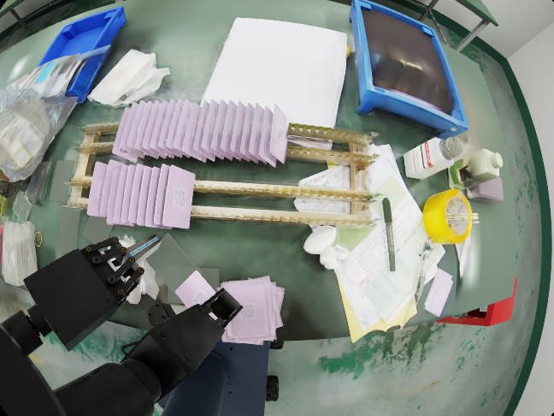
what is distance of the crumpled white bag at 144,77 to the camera 0.392 meters
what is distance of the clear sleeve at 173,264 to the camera 0.357 meters
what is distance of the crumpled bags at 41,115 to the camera 0.310 meters
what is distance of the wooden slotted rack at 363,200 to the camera 0.377 meters
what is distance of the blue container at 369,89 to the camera 0.364 meters
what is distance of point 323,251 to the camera 0.340 meters
